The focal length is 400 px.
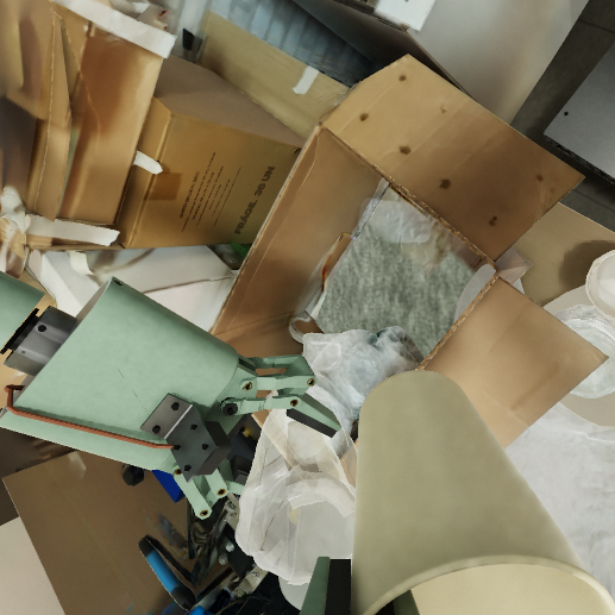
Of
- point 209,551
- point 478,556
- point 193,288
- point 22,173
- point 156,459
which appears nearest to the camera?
point 478,556

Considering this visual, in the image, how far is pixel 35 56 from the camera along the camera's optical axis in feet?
1.39

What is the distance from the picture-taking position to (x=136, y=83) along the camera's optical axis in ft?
1.57

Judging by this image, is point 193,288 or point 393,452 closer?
point 393,452

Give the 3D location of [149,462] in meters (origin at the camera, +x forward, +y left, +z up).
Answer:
(0.276, 0.098, -0.097)

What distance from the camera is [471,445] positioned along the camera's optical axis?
147 millimetres

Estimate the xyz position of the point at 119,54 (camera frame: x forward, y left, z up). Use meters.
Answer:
(0.447, 0.205, 0.283)

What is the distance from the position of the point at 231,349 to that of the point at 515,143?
0.34 metres

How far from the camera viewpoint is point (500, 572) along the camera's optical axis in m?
0.16

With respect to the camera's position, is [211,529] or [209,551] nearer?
[209,551]

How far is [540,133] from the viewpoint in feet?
3.84

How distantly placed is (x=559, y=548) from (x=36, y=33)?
57.7cm

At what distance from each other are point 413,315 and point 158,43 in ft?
1.72

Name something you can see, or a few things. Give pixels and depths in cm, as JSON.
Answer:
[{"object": "open brown cardboard box", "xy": [508, 186], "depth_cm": 36.4}]

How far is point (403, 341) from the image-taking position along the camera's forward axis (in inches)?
25.70

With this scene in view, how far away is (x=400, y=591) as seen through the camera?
0.359 feet

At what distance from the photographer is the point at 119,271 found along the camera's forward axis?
60.9 centimetres

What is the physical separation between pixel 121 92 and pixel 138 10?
9.7 centimetres
